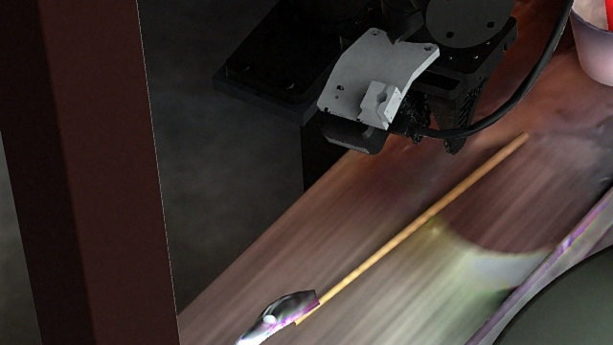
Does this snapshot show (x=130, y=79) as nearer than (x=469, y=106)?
Yes

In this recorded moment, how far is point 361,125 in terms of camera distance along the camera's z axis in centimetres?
150.5

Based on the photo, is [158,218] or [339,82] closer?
[158,218]

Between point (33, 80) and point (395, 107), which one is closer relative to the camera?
point (33, 80)

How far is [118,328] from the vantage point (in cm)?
110.8

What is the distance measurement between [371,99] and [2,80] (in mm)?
502

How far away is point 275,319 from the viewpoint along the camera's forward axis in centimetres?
149.0

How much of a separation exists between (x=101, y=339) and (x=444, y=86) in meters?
0.484

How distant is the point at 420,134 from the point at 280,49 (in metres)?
0.292

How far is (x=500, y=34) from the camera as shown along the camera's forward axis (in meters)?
1.534

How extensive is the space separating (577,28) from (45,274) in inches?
29.13

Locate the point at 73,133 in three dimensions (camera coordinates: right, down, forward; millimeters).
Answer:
(-99, -16, 1005)

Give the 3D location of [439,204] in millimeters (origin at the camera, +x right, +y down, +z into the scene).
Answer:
(94, 23, 1682)

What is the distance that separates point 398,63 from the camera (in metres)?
1.509

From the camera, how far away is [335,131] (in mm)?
1511

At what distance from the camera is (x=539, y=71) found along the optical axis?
4.880 feet

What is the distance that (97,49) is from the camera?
0.991m

